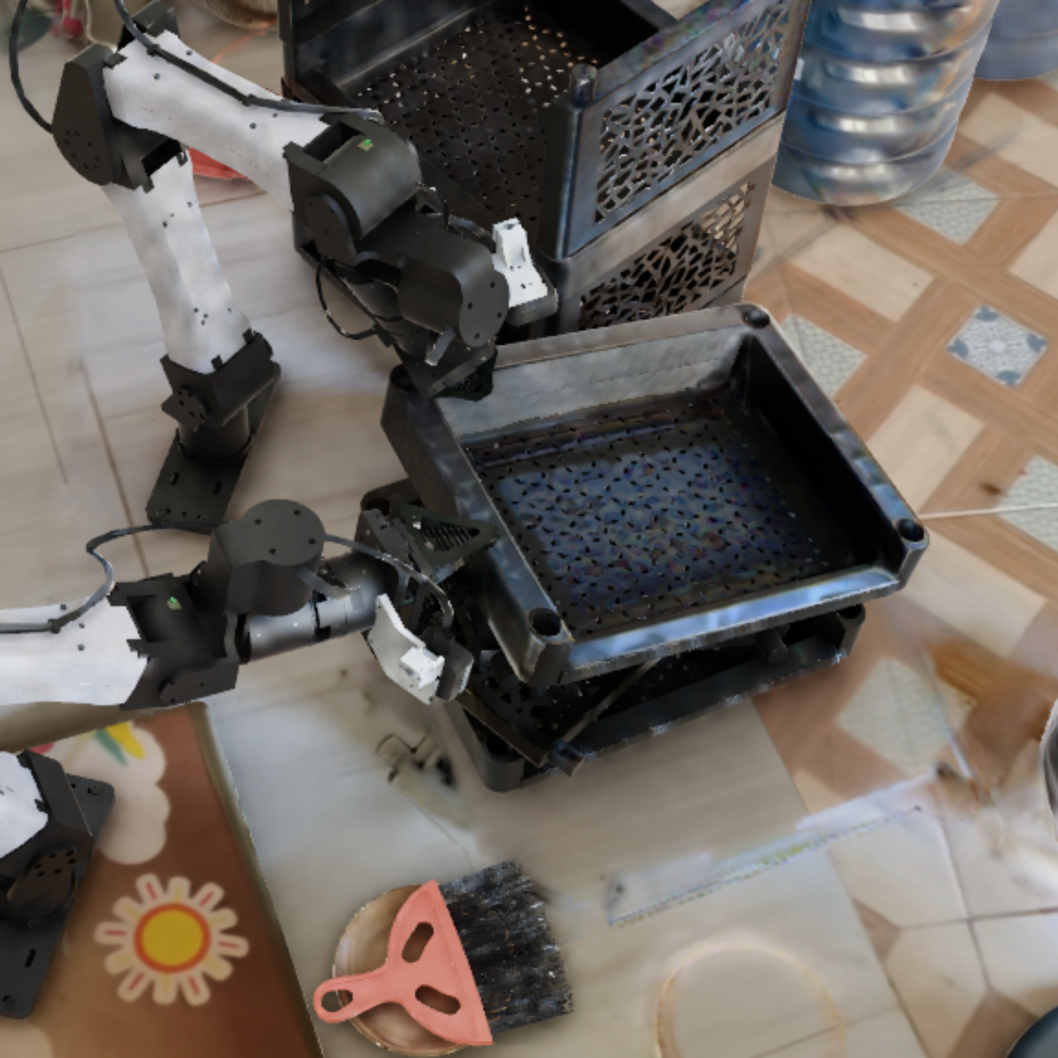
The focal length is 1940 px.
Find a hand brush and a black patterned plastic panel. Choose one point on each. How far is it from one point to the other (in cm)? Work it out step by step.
Hand brush: pixel (366, 990), depth ≈ 148.7 cm
Black patterned plastic panel: pixel (566, 206), depth ≈ 152.6 cm
Difference in the image plane ≈ 62.7 cm
Depth difference = 152.6 - 148.7 = 3.9 cm
Straight-line distance = √(difference in the image plane² + depth difference²) = √(62.7² + 3.9²) = 62.8 cm
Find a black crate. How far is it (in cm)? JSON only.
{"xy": [726, 360], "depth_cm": 169.3}
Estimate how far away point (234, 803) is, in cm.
158.6
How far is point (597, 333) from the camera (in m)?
1.611
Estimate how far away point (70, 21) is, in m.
2.061
